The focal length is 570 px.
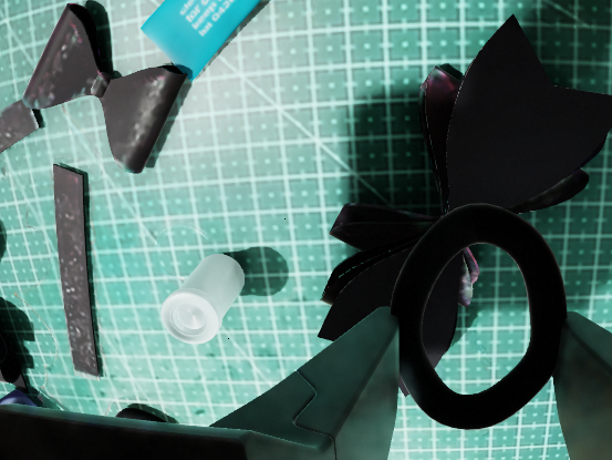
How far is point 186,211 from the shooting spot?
0.576ft

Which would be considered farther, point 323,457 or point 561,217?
point 561,217

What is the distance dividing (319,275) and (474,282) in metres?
0.047

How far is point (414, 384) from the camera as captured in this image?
105 millimetres

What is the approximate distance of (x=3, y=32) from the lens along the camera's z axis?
0.549 ft

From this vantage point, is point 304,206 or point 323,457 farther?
point 304,206

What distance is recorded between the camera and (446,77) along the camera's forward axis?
0.138 m

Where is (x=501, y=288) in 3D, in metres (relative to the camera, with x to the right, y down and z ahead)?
(0.058, 0.017, 0.164)

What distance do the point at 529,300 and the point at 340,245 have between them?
0.079 meters

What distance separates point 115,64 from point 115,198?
4.2cm

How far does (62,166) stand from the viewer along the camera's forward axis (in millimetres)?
177

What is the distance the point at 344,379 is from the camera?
75 mm

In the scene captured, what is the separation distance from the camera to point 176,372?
19.9 centimetres

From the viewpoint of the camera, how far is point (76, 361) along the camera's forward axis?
204 millimetres

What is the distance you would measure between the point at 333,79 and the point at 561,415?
4.08 inches

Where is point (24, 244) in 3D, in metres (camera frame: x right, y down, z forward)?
(-0.103, 0.003, 0.194)
